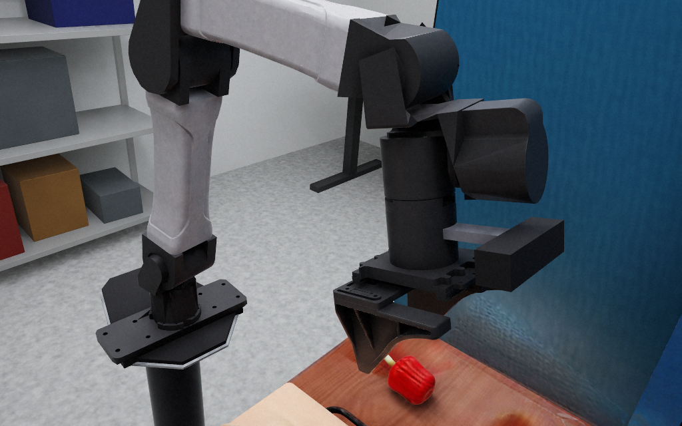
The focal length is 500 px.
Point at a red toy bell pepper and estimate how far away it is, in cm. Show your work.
Location: (409, 375)
Endpoints: (394, 390), (420, 363)
Size in pixels = √((420 - 394)² + (390 - 363)²) = 37 px
Actual size ≈ 4.7 cm
Distance = focal length × actual size / size in pixels = 500 × 4.7 / 37 = 63.5 cm
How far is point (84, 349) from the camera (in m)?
1.738
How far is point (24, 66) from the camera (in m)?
1.846
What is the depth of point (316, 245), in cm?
244.6
